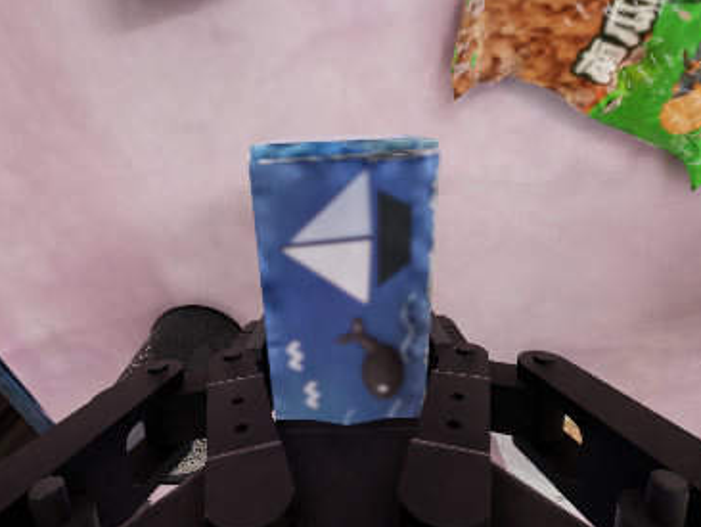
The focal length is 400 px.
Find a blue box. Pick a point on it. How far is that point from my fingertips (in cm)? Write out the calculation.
Where the fingertips would meet: pixel (348, 335), depth ≈ 15.0 cm
Blue box: pixel (374, 190), depth ≈ 10.2 cm
Forward = object depth − fingertip depth = 10.2 − 15.0 = -4.8 cm
Right of the fingertips ≈ 0.5 cm
Down from the fingertips ≈ -4.6 cm
Straight-line distance = √(forward² + right² + down²) = √((-4.8)² + 0.5² + (-4.6)²) = 6.7 cm
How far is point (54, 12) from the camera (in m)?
0.236
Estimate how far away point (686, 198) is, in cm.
27.4
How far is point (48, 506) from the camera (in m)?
0.066
